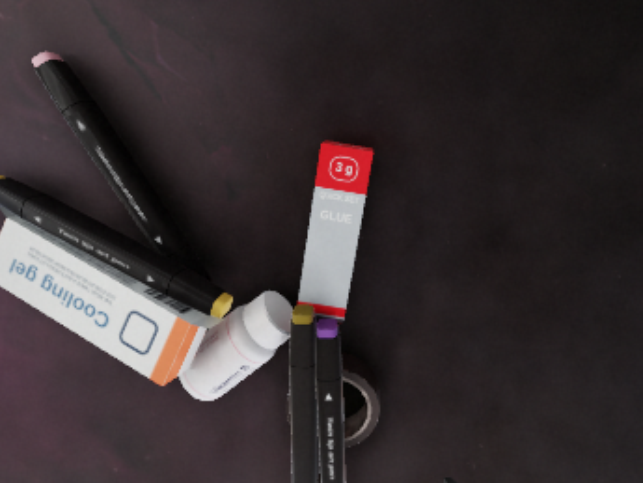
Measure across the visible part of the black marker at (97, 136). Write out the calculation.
Physical size ≈ 10.6 cm
Opposite edges: (41, 52), (159, 229)
Apparent size = √((159 - 41)² + (229 - 52)²) = 213 px
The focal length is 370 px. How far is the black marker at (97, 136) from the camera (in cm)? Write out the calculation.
Distance = focal length × physical size / apparent size = 370 × 10.6 / 213 = 18.4 cm
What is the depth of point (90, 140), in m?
0.190
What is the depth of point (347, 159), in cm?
18.2
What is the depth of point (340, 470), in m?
0.210
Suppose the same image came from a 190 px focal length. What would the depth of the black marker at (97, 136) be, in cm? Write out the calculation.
Distance = focal length × physical size / apparent size = 190 × 10.6 / 213 = 9.5 cm
